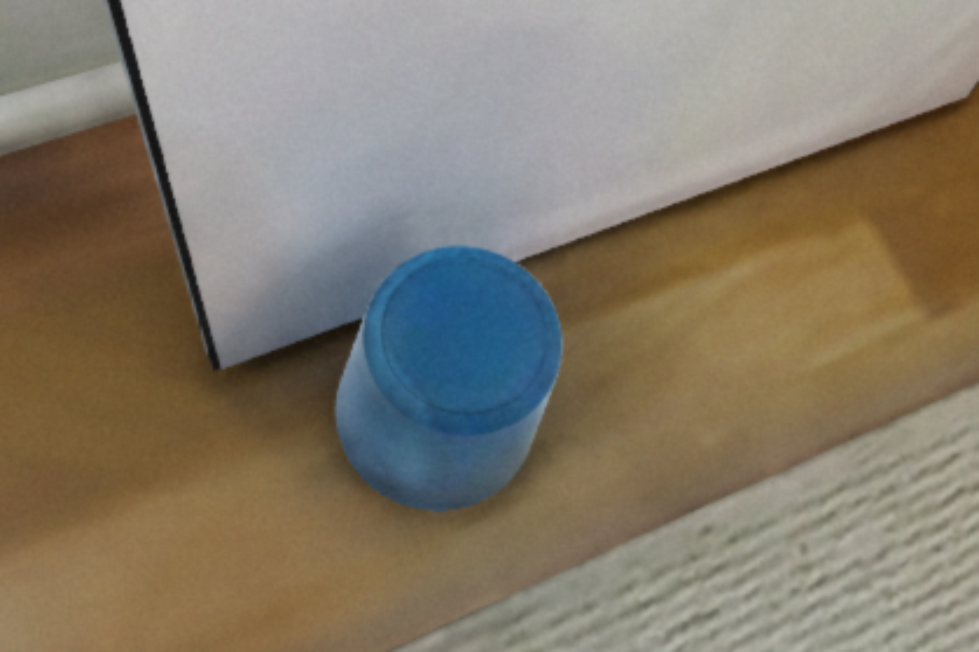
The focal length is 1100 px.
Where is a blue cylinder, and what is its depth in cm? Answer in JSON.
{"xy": [447, 403], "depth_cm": 32.3}
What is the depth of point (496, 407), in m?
0.324
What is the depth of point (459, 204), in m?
0.367
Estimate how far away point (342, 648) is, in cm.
37.7
